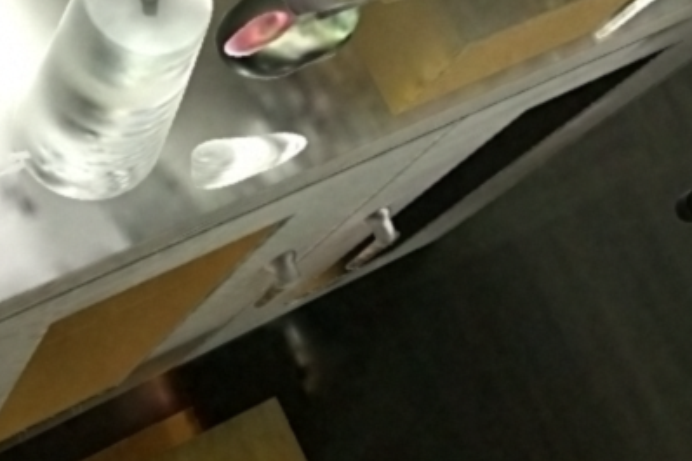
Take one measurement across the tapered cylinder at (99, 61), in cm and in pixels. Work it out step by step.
Real size ≈ 7.3 cm
Edge pixels: (52, 38), (180, 102)
Size in the image = √((180 − 52)² + (102 − 38)²) = 143 px
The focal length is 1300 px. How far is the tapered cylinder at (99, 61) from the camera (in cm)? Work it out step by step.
Depth = focal length × real size / size in the image = 1300 × 7.3 / 143 = 66.4 cm
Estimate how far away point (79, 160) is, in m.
0.723
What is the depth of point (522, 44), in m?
0.854
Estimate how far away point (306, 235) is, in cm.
115.5
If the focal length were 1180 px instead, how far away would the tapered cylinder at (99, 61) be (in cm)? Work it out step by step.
Depth = focal length × real size / size in the image = 1180 × 7.3 / 143 = 60.2 cm
